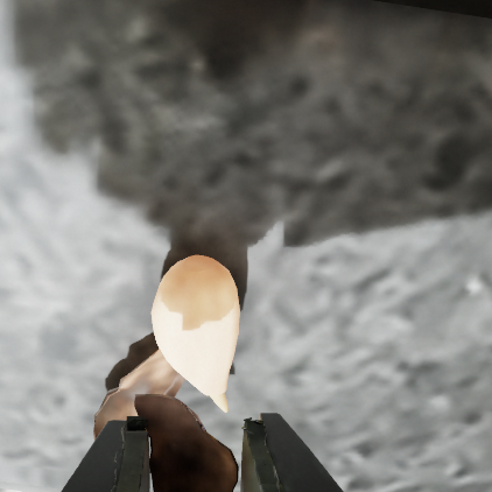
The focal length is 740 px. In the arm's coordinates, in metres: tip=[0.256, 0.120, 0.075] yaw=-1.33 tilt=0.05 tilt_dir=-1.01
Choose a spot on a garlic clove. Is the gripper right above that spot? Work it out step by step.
Garlic clove: pixel (203, 296)
Where the gripper would land: (185, 345)
Offset right in the picture ≈ 0.003 m
Offset up in the picture ≈ 0.009 m
Picture right, in the arm's axes = (cos(yaw), sin(yaw)) = (cos(-1.33), sin(-1.33)) = (0.238, -0.971)
Picture up, in the arm's axes = (-sin(yaw), cos(yaw)) = (0.971, 0.238)
Move = offset right * picture right + offset up * picture up = 0.003 * (0.238, -0.971) + 0.009 * (0.971, 0.238) = (0.009, -0.001) m
Target = tip + move = (0.256, 0.120) + (0.009, -0.001) = (0.265, 0.119) m
Length of the move = sqrt(0.009^2 + (-0.001)^2) = 0.009 m
Lined up (within 0.02 m)? 0.009 < 0.02, so yes
